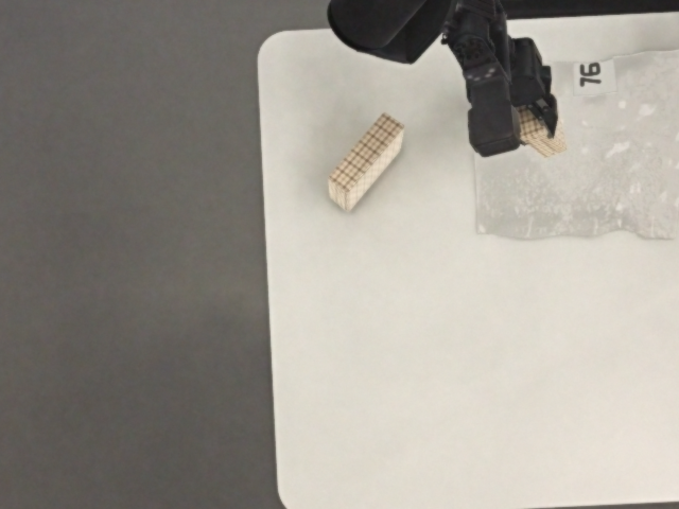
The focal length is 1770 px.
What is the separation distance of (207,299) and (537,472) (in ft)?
3.221

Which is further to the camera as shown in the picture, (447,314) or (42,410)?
(42,410)

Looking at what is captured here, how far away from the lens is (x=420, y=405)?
211.0 cm

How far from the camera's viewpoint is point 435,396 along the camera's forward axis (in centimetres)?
211.1

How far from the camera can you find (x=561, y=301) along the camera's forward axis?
2129 millimetres

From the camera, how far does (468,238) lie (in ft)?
7.036

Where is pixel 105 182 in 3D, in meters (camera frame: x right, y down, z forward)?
(-0.395, -0.121, 2.985)

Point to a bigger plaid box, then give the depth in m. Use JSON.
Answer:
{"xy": [350, 180], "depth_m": 2.054}

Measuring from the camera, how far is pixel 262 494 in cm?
288.1

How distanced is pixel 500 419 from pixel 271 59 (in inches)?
20.64

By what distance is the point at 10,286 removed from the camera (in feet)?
9.697

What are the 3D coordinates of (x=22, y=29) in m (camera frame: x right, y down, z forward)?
(-0.544, -0.387, 3.040)

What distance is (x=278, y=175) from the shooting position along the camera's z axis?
7.098 ft

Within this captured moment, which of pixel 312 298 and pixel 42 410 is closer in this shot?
pixel 312 298

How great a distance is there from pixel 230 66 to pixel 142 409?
603 mm

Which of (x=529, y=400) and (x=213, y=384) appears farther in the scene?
(x=213, y=384)

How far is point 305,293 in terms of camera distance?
2.137 m

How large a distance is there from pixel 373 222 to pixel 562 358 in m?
0.281
